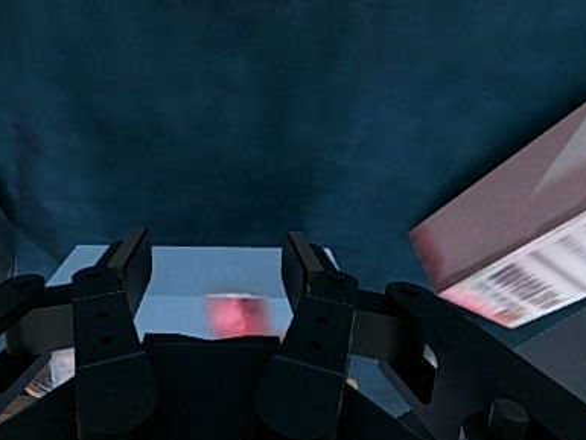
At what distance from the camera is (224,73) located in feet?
0.471

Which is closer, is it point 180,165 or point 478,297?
point 180,165

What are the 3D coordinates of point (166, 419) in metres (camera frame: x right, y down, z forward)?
(-0.022, 0.032, 0.062)

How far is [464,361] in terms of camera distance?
8.9cm

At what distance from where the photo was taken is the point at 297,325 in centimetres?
8.3

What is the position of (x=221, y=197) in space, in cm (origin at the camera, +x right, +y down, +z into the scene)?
(-4.2, -1.3, 19.5)

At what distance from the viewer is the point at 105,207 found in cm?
18.9

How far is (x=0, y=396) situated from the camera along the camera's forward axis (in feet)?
0.266

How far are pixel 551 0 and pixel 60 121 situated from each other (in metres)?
0.195

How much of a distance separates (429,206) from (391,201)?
21mm

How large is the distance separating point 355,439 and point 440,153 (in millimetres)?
154

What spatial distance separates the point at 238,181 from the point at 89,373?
0.454ft

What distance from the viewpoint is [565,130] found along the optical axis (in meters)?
0.185

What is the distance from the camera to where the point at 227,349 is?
8.2cm

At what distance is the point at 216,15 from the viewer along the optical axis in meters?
0.126

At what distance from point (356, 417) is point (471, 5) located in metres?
0.140

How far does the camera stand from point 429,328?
3.87 inches

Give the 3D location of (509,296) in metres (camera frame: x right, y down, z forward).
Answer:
(0.099, 0.034, 0.216)

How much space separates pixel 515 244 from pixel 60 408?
0.183 meters
